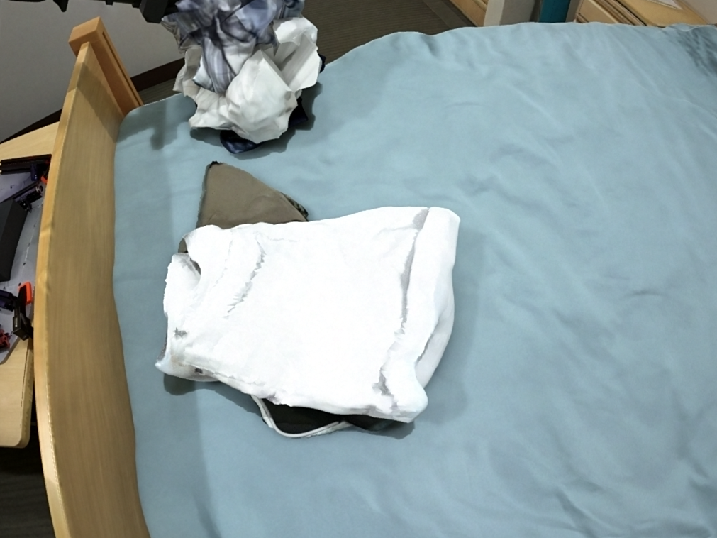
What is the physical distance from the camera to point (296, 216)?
569 millimetres

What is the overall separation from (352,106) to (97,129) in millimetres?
450

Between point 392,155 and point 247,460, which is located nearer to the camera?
point 247,460

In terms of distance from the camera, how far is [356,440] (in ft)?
1.46

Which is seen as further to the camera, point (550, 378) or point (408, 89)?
point (408, 89)

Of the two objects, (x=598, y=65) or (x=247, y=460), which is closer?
(x=247, y=460)

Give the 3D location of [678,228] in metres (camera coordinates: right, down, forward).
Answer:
(0.547, -0.075, 0.573)

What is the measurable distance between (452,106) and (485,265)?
1.014ft

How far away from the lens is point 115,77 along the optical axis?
0.67 m

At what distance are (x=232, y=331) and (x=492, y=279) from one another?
1.117ft

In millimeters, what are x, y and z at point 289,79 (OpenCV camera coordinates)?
(-108, -298, 612)

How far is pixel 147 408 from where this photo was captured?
47.3cm

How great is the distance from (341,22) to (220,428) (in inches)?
94.21

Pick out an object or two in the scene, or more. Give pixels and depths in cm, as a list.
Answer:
- plaid shirt [242, 13]: 49.1 cm
- dresser [485, 6]: 194.4 cm
- white cloth [318, 343]: 44.6 cm

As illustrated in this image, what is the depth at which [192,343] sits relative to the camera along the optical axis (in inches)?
17.02

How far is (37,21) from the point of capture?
1.36 m

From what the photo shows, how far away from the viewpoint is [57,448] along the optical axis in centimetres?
29.0

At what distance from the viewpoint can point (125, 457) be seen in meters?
0.42
